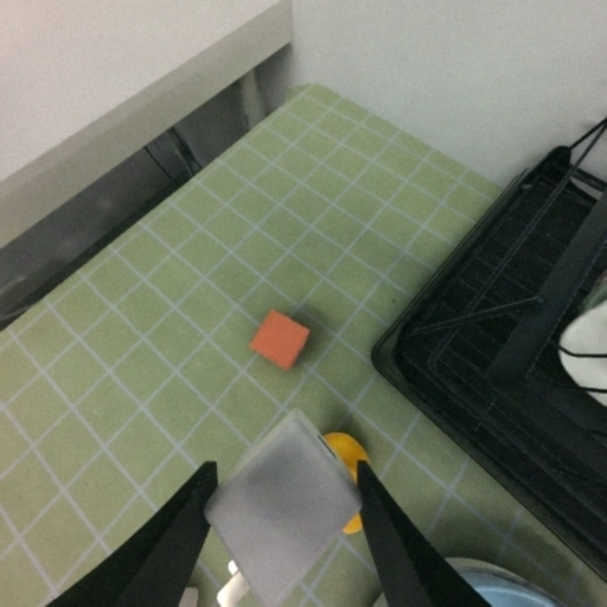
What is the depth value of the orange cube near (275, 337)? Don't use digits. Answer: Sixteen centimetres.
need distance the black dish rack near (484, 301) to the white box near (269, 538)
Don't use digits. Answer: Twenty-three centimetres.
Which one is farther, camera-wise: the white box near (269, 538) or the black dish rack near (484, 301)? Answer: The black dish rack.
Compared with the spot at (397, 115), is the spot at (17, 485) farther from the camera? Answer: Nope.
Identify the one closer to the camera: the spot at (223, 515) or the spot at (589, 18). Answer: The spot at (223, 515).
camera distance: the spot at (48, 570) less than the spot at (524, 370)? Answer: Nope.
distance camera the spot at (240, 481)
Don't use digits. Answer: Nine centimetres.
